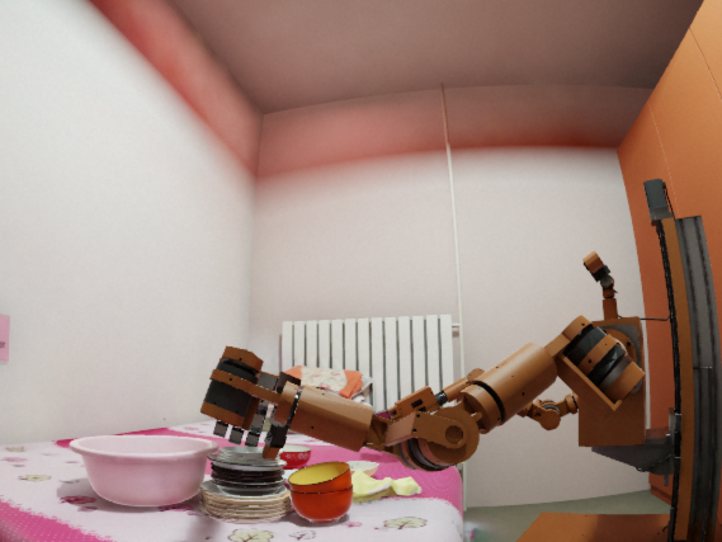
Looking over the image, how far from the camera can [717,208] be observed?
130.6 cm

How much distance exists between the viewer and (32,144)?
1.146 m

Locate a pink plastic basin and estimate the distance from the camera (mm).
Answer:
(124, 471), 659 mm

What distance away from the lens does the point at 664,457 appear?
759mm

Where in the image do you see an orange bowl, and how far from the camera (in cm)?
[331, 472], 84.0 cm

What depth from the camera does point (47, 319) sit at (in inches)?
47.56

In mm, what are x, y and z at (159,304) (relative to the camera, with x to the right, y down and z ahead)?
(-958, 144, 1861)

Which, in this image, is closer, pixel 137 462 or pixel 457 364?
pixel 137 462

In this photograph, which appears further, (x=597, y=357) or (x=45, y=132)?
(x=45, y=132)

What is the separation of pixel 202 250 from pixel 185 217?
22.7 centimetres

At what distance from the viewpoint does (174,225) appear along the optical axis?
202.1 centimetres

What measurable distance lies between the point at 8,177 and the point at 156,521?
46.93 inches

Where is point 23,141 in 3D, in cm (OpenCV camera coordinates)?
(-116.7, -46.6, 110.5)

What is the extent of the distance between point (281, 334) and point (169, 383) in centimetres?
92.7

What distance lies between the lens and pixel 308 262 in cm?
275.3

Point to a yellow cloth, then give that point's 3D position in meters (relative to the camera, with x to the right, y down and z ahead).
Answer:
(377, 488), at (0.034, 0.496, 0.886)

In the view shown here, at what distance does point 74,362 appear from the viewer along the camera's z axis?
1.307 metres

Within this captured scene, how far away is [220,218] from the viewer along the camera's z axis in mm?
2475

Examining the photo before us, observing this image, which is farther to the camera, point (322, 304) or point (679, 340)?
point (322, 304)

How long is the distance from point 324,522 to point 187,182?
1918mm
